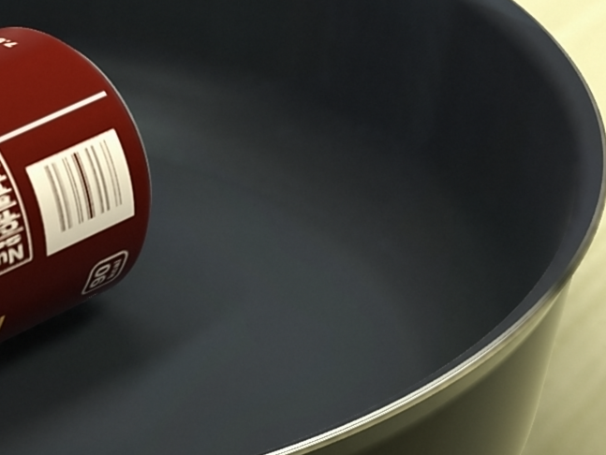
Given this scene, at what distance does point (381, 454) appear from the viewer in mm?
550

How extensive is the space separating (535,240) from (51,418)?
4.00 inches

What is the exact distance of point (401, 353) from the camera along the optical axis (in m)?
0.670

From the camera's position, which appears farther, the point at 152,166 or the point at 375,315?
the point at 152,166

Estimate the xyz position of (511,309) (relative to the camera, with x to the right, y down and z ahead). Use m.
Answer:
(0.042, 0.016, 0.662)

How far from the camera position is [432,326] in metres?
0.677

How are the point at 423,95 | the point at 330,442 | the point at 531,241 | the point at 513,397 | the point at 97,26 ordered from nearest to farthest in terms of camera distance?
the point at 330,442 → the point at 513,397 → the point at 531,241 → the point at 423,95 → the point at 97,26

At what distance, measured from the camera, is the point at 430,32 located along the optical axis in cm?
70.0

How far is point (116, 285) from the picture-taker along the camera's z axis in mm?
691

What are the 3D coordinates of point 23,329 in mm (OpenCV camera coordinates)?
(-55, 20, 655)

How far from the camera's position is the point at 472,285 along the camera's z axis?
2.231 ft

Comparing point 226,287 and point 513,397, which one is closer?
point 513,397

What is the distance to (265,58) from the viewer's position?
0.737 meters

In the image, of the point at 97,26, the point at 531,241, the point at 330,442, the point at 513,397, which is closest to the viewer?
the point at 330,442

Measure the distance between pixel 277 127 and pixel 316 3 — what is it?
30mm

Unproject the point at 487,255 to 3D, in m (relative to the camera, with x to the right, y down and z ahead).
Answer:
(0.038, 0.006, 0.680)

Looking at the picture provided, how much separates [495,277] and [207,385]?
0.064 metres

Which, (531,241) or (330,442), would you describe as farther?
(531,241)

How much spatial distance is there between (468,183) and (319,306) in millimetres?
41

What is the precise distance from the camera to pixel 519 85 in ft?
2.199

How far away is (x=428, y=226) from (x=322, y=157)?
0.125 feet

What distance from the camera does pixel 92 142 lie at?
2.123 ft

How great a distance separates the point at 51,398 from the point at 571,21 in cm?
22.4
